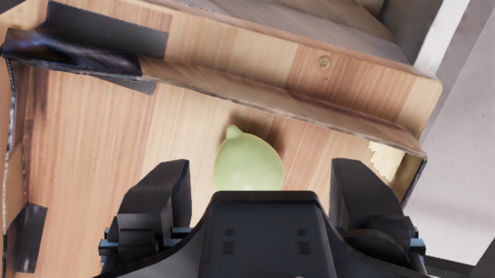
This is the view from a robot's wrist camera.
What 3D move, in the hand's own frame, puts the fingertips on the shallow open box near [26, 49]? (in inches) 3.9 in left, then 1.6 in up, then 1.6 in forward
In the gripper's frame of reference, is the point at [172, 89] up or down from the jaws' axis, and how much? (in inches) 0.6 in up
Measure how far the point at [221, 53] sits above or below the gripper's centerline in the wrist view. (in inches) 1.3 in up
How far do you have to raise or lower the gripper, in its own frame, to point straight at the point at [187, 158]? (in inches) 1.0 in down
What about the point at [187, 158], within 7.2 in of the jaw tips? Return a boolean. true
